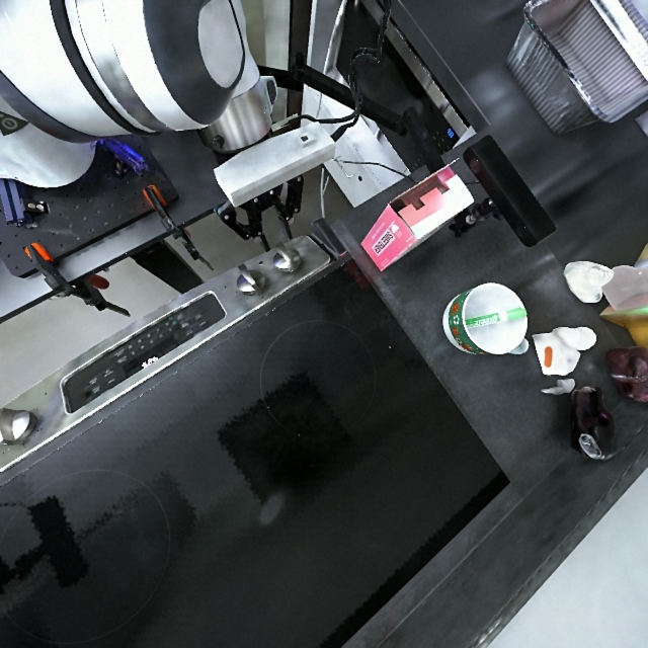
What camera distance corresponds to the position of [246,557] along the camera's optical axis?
46.1cm

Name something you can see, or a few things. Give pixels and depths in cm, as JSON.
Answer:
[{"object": "stove knob", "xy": [288, 257], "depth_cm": 51.7}, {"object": "white packaging", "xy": [558, 341], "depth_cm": 59.1}, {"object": "pink sweetener box", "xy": [395, 232], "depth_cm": 45.3}, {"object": "white plastic wrapper", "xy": [584, 284], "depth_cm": 58.3}]

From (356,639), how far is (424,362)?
0.47m

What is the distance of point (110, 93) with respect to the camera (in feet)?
0.69

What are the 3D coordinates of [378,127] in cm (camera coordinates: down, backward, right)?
(-76.0, -112.5, 20.9)

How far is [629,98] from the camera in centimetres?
62.1

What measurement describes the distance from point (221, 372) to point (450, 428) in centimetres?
42.4

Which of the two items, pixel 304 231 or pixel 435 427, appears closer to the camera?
pixel 435 427

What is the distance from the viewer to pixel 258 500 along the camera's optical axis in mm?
475

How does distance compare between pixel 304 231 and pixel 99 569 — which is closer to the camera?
pixel 99 569

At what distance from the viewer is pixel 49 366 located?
1270 millimetres

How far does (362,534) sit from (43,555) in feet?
1.57

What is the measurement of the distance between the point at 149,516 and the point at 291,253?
485mm

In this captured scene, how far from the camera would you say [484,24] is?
0.69 meters

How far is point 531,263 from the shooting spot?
62.1cm

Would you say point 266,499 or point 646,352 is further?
point 646,352

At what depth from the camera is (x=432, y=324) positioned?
22.38 inches

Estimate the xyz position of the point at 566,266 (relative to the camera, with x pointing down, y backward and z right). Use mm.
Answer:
(-120, -609, 507)
